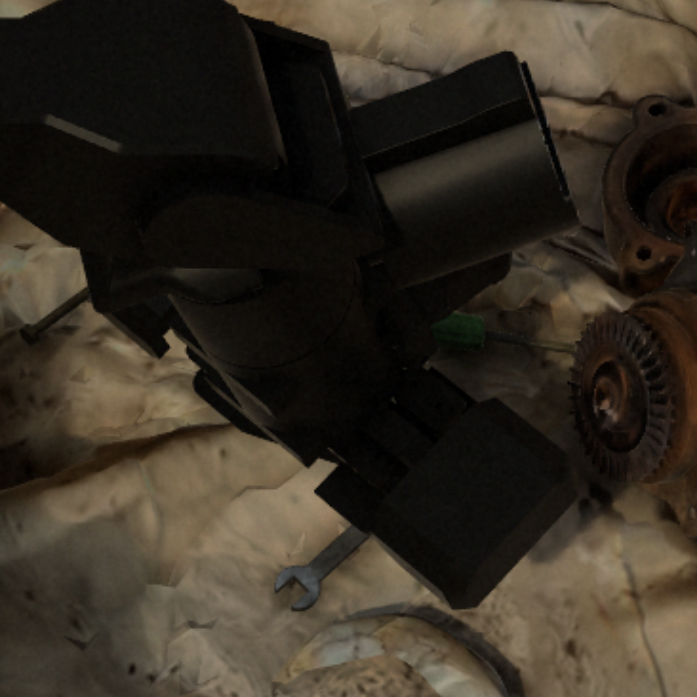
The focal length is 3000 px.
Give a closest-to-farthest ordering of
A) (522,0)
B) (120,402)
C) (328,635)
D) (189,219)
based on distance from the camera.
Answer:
(189,219)
(328,635)
(120,402)
(522,0)

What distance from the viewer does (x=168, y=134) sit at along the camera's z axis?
2.756 ft

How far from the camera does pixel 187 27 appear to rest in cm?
86.6

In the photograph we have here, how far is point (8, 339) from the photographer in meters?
1.180

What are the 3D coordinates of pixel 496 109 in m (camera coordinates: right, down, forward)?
(0.044, -0.071, 0.891)

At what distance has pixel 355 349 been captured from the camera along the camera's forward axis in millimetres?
966

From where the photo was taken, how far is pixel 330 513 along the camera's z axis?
1.124 meters

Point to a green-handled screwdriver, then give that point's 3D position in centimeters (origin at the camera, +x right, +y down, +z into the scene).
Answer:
(448, 334), at (3.9, -0.6, 117.1)

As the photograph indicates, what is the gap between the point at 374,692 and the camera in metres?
1.087

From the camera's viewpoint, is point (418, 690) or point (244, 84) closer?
point (244, 84)

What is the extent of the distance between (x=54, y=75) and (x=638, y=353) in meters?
0.314

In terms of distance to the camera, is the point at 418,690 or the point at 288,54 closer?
the point at 288,54

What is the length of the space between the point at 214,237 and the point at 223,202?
0.016 metres

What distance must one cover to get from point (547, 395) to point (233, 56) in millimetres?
342

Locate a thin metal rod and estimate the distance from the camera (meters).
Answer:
[31, 330], 1.172 meters

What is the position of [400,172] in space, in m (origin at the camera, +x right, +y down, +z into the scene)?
(0.016, -0.053, 0.903)

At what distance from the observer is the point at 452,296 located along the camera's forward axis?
1.002 meters

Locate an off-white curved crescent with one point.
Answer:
[398,637]

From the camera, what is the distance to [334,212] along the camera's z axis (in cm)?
87.4

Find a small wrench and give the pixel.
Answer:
(336, 547)

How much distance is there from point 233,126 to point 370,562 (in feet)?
0.995
